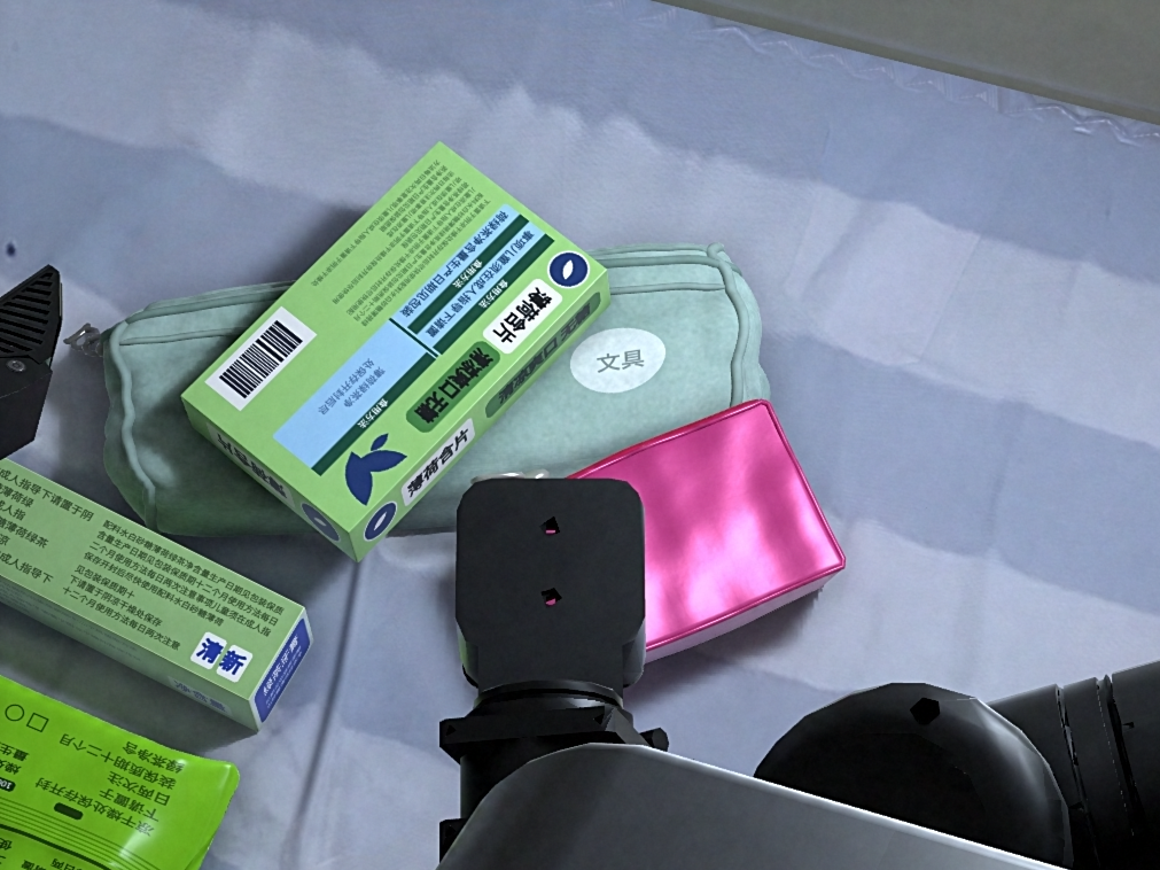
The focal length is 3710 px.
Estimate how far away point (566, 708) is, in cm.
85.2
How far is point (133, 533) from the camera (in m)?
1.197
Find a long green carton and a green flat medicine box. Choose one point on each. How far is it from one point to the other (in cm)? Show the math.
Long green carton: pixel (199, 647), depth ≈ 118.2 cm
Green flat medicine box: pixel (339, 436), depth ≈ 118.0 cm
Offset in the image plane ≈ 8.1 cm
Depth offset = 118.2 − 118.0 = 0.2 cm
Distance = √(offset in the image plane² + depth offset²) = √(8.1² + 0.2²) = 8.1 cm
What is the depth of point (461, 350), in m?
1.191
